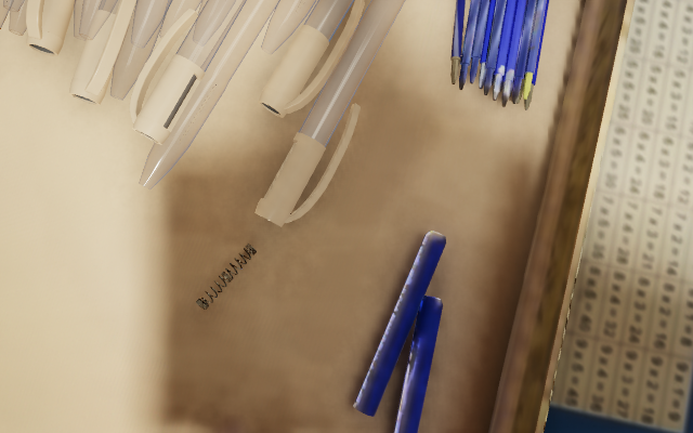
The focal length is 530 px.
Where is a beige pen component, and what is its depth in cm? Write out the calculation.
Pixel: (157, 116)
Edges: (157, 46), (204, 73)
Span in pixels = sqrt((204 - 157)^2 + (73 - 46)^2) = 54 px
Real span ≈ 1.6 cm
Distance = focal length * real span / span in pixels = 530 * 1.6 / 54 = 15.7 cm
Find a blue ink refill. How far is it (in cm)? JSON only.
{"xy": [528, 70], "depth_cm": 16.6}
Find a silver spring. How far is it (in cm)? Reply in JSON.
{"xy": [203, 305], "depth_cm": 16.1}
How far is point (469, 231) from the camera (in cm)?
16.7
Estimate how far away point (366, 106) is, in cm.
17.2
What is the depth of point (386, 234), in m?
0.17
